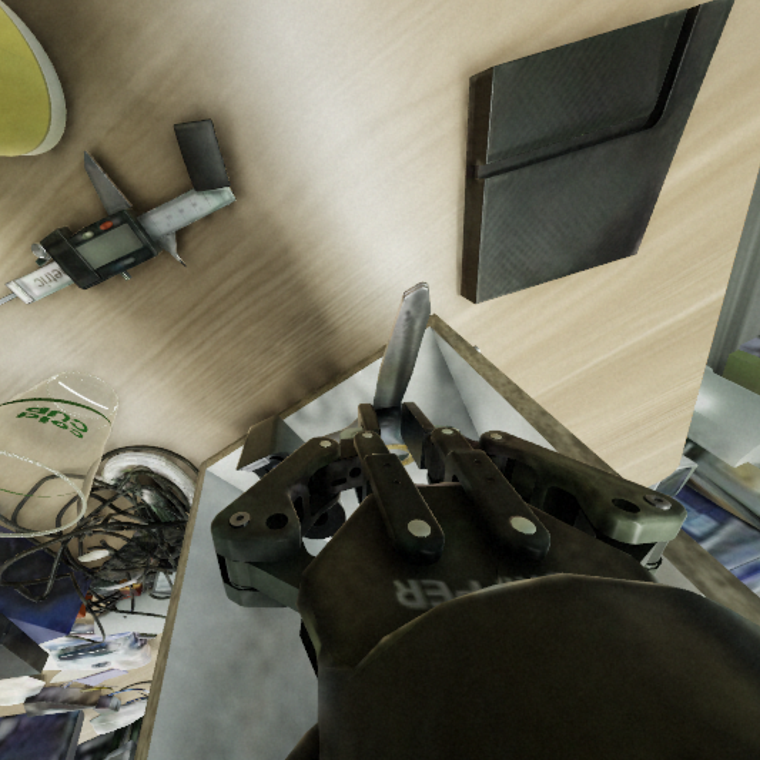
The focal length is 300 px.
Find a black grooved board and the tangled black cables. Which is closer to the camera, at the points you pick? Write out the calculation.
Black grooved board: at (588, 131), depth ≈ 20.4 cm
Tangled black cables: at (129, 562), depth ≈ 39.6 cm
Depths: 20.4 < 39.6
Closer to the camera: black grooved board
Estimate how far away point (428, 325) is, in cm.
28.6
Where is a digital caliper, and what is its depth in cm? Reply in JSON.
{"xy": [104, 258], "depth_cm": 20.6}
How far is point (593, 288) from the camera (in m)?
0.310
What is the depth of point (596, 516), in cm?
8.7
